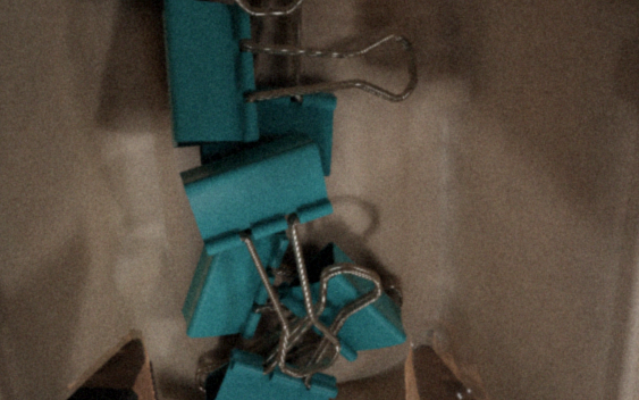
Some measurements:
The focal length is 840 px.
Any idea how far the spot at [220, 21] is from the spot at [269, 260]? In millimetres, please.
About 52 mm.

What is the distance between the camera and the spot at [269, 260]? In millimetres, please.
About 178 mm.

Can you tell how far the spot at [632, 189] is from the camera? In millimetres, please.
About 138 mm.

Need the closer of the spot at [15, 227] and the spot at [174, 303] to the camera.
The spot at [15, 227].

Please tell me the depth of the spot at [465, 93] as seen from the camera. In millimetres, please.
About 175 mm.

